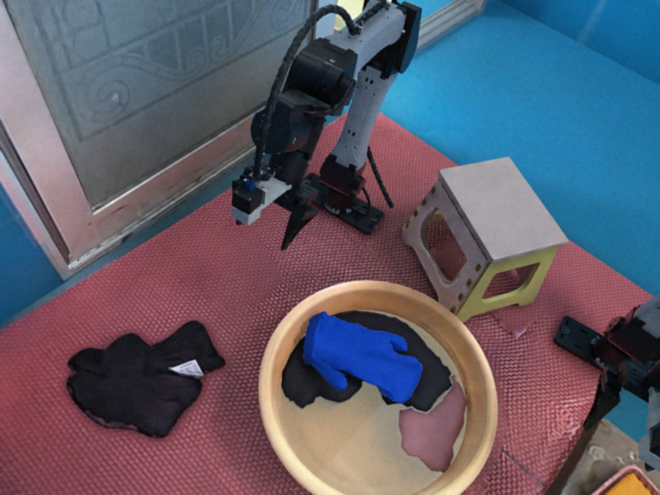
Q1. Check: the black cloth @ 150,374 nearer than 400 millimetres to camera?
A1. no

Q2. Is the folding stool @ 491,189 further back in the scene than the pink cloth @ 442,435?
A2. yes

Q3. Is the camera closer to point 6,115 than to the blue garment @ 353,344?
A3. yes

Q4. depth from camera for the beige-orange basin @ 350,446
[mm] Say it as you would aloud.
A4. seven hundred ninety-eight millimetres

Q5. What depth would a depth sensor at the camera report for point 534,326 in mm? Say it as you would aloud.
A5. one thousand thirty-one millimetres

